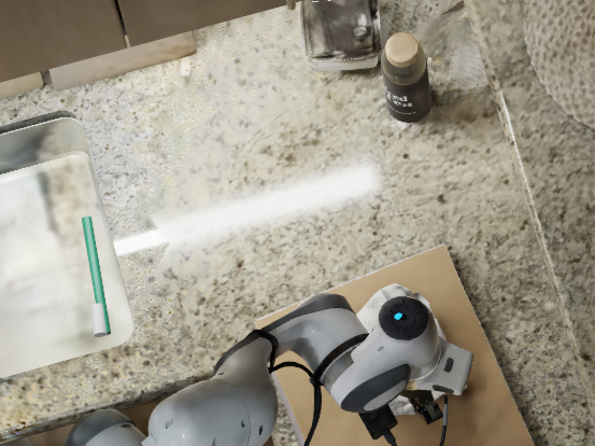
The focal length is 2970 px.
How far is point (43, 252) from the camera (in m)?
4.799
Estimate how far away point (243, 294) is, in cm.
460.8
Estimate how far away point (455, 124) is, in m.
4.693
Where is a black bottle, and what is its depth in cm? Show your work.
Position in the image: (407, 81)
Endpoints: (384, 86), (429, 80)
Apparent span = √((429 − 384)² + (86 − 80)²) = 45 px
Physical span ≈ 7.0 cm
Distance from the camera = focal length × physical span / apparent span = 2970 × 7.0 / 45 = 462.0 cm
